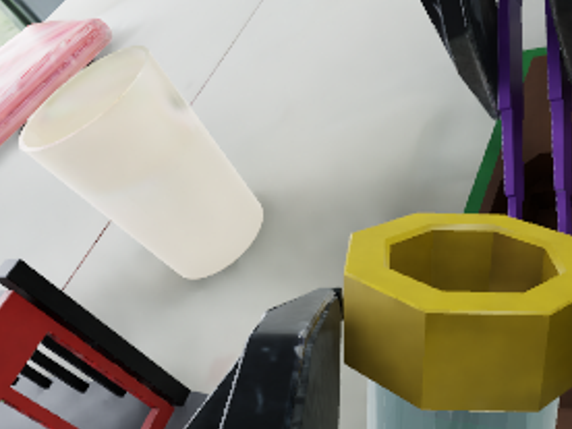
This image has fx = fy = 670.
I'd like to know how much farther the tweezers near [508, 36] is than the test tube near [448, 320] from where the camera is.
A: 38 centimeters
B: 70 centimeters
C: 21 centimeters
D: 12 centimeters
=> D
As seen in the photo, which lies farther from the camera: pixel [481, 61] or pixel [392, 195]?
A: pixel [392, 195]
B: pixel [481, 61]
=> A
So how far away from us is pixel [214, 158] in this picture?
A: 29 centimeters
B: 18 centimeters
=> A
